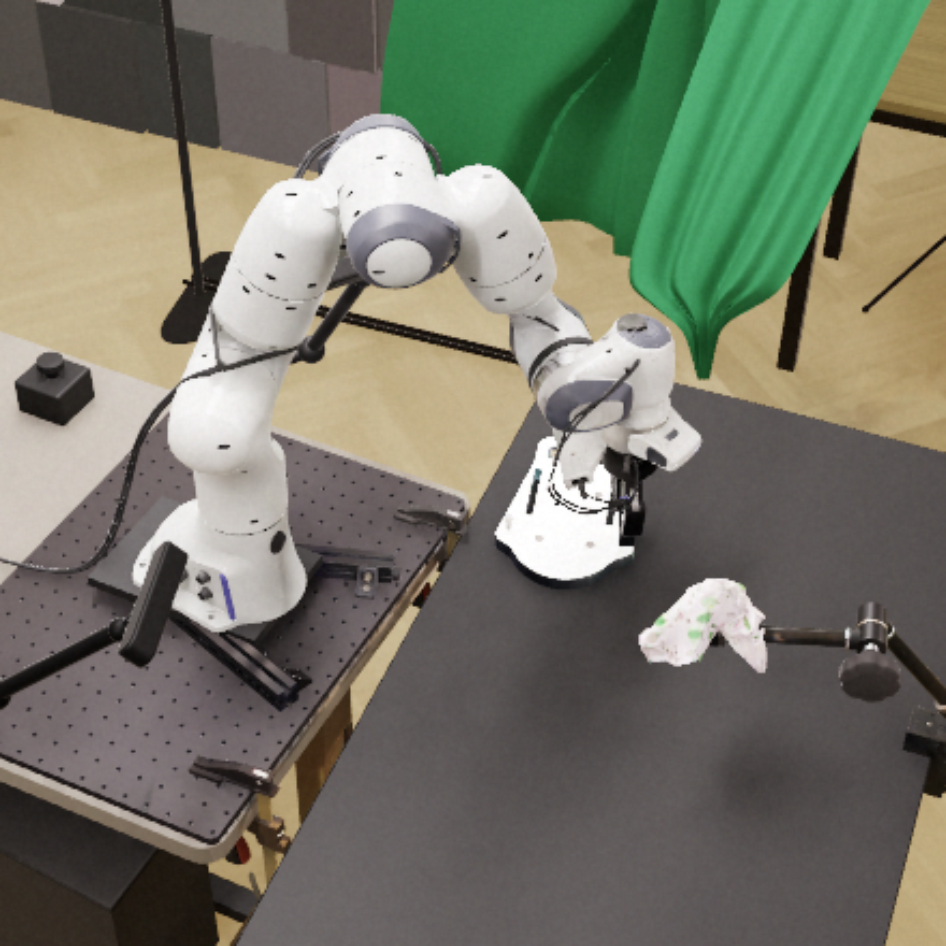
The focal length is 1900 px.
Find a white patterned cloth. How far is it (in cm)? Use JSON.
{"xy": [695, 607], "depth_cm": 216.5}
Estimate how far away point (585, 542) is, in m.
2.591
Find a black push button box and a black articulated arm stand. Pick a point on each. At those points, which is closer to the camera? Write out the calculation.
Black push button box: pixel (44, 396), depth ≈ 271.3 cm
Black articulated arm stand: pixel (944, 729), depth ≈ 236.7 cm
Comparison: 236.7 < 271.3
Closer: black articulated arm stand
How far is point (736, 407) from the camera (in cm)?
285.3
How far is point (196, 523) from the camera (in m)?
2.377
